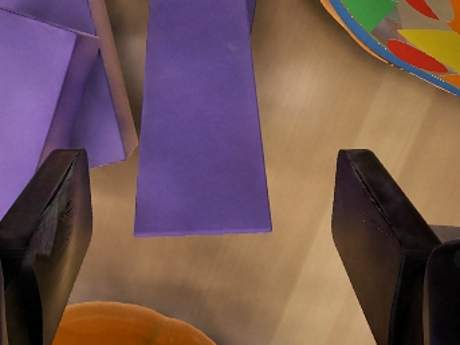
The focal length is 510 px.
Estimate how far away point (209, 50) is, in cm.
17.5
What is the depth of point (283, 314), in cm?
25.2
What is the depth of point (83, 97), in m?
0.203
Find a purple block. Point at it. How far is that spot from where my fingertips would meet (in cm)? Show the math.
Where the fingertips would meet: at (212, 179), depth ≈ 11.5 cm
Purple block: at (223, 195), depth ≈ 13.9 cm
Ahead = object depth − fingertip depth = 13.9 − 11.5 = 2.4 cm
Right of the fingertips ≈ 0.3 cm
Down from the fingertips ≈ 0.8 cm
Straight-line distance = √(ahead² + right² + down²) = √(2.4² + 0.3² + 0.8²) = 2.5 cm
